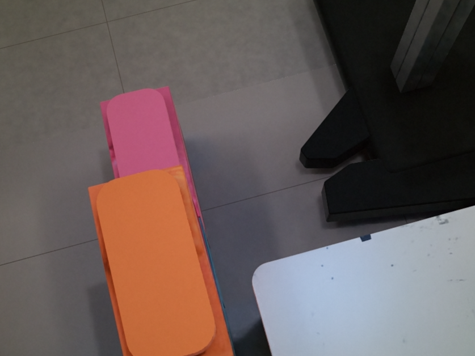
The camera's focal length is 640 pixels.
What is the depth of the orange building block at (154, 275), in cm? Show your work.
Physical size ≈ 15.3 cm
Edge pixels: (108, 288), (208, 262)
Size in pixels = √((208 − 108)² + (288 − 262)²) = 103 px
Depth = focal length × physical size / size in pixels = 640 × 15.3 / 103 = 95.1 cm
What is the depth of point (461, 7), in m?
1.242
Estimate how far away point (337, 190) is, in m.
1.499
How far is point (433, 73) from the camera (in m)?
1.504
